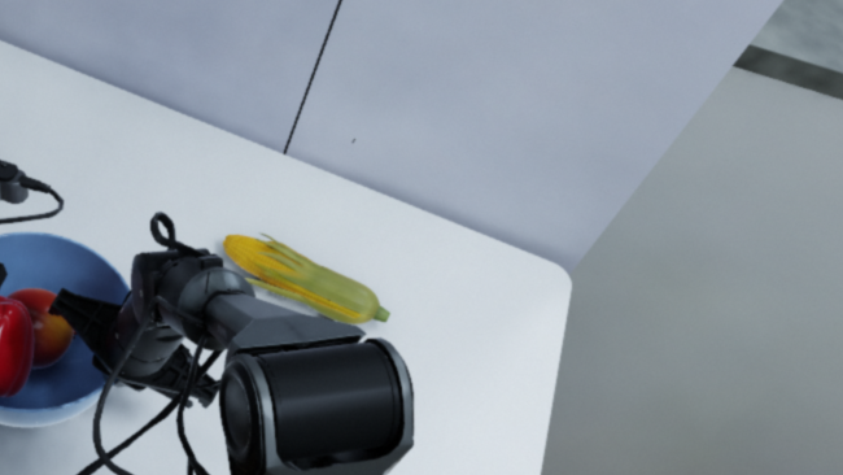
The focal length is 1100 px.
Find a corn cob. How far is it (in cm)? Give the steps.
Location: (344, 297)
Opposite edges: (223, 241), (377, 320)
Span in the image = √((377 - 223)² + (320 - 241)²) = 173 px
True span ≈ 19.3 cm
Depth = focal length · true span / span in the image = 1100 · 19.3 / 173 = 122.7 cm
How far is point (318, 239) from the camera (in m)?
1.31
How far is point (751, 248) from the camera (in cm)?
148.6
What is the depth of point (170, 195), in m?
1.29
